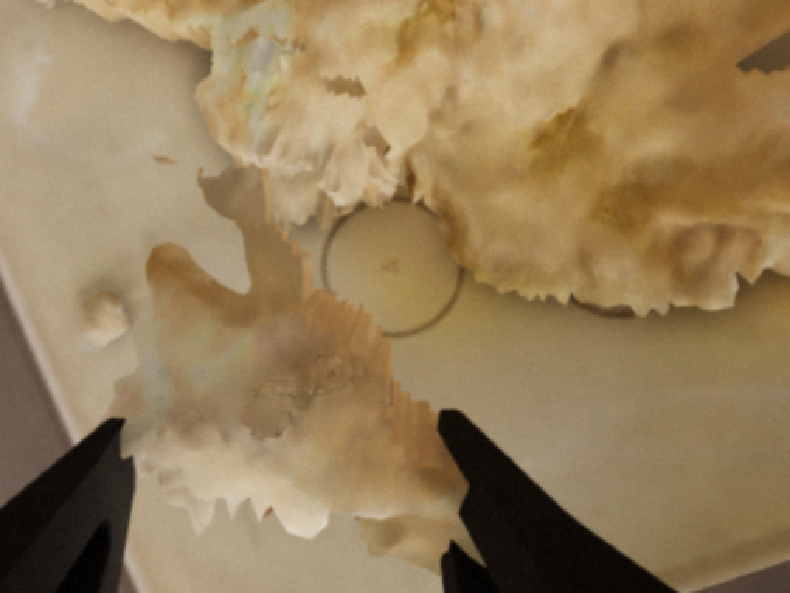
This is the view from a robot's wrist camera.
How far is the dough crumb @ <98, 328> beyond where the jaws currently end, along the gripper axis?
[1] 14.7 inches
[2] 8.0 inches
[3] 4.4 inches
3
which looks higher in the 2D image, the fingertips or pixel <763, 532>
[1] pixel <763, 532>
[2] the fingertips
2
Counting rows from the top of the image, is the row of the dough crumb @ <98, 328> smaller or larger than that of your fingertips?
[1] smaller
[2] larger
1
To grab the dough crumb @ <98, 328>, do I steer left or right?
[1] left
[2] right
1
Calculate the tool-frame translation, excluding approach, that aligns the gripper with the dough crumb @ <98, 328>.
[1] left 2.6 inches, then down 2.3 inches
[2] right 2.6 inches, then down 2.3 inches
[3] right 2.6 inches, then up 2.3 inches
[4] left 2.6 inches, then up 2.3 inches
1
